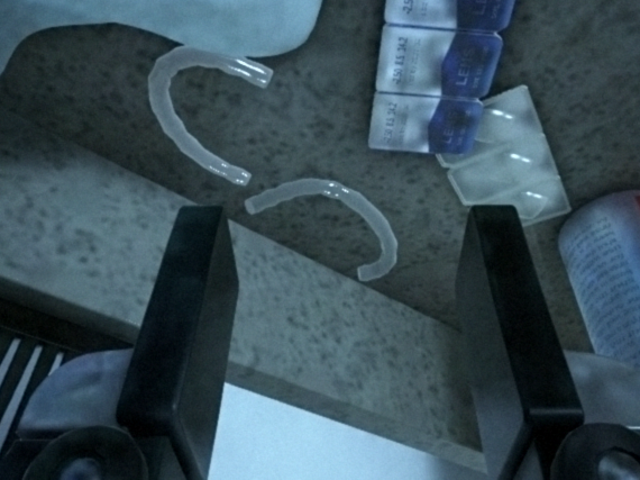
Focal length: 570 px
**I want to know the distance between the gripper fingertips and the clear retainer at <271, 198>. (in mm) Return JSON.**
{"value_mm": 183}

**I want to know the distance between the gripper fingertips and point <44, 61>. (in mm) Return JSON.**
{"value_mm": 194}

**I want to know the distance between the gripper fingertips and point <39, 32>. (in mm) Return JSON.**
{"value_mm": 189}

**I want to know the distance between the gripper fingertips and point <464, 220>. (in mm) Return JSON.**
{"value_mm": 210}

